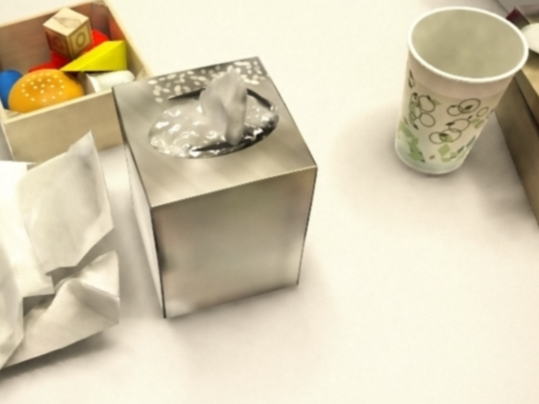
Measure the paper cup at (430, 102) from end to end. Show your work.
Real span ≈ 13.1 cm
Opposite edges: (398, 154), (488, 11)
Span in pixels = √((488 − 398)² + (154 − 11)²) = 169 px
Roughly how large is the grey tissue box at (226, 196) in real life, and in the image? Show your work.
Real span ≈ 16.9 cm
Opposite edges: (196, 68), (251, 296)
Span in pixels = √((251 − 196)² + (296 − 68)²) = 235 px
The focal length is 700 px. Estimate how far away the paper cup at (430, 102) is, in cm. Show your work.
Distance = focal length × real span ÷ span in pixels = 700 × 13.1 ÷ 169 = 54.3 cm
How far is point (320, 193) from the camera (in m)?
0.586
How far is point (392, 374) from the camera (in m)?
0.483
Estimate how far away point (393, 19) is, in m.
0.731
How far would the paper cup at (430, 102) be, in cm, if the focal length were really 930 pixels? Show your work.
Distance = focal length × real span ÷ span in pixels = 930 × 13.1 ÷ 169 = 72.1 cm
